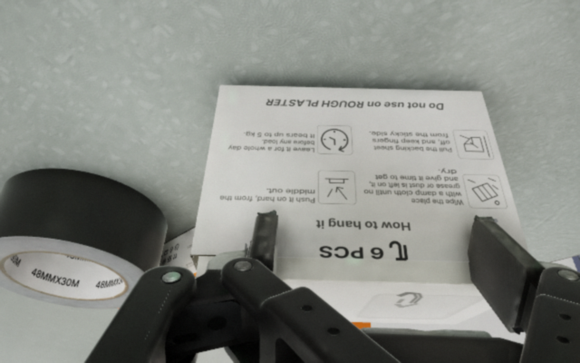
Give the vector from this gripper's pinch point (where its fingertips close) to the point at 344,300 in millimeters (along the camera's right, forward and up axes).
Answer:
(-8, 15, -31)

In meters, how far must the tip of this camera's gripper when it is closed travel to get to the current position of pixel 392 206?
0.015

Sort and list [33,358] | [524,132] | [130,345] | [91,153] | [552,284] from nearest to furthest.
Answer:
[130,345], [552,284], [524,132], [91,153], [33,358]

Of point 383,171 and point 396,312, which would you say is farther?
point 396,312

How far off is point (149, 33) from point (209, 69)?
0.103 ft

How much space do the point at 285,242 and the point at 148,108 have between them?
0.391ft

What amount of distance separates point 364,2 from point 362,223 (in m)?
0.093

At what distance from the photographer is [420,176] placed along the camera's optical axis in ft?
0.610

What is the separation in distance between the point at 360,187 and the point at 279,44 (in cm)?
7.6

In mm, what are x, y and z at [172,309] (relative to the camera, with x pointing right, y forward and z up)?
(-27, 102, -30)

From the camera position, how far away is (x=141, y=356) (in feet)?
0.276

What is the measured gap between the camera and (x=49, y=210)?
26.2 cm

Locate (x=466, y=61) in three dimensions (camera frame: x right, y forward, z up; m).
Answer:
(0.084, 0.207, 0.057)

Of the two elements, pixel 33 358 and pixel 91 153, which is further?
pixel 33 358

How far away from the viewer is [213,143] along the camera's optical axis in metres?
0.194

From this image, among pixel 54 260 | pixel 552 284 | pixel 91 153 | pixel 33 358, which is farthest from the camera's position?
pixel 33 358

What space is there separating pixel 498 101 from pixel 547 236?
0.550ft

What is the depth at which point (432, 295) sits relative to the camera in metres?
0.175

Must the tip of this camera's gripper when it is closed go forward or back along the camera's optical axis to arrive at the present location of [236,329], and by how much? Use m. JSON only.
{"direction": "back", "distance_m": 0.056}

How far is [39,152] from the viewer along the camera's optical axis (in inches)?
10.53

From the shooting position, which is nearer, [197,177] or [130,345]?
[130,345]

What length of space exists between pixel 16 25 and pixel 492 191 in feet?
0.724

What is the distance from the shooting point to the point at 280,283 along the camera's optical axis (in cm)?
11.0

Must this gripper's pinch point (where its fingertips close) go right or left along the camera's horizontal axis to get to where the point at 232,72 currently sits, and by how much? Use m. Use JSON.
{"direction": "left", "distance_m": 0.060}

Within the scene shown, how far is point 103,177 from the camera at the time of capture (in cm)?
28.6

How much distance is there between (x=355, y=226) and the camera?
172 mm

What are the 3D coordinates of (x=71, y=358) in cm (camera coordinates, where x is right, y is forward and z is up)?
(-33.3, 66.2, -26.8)
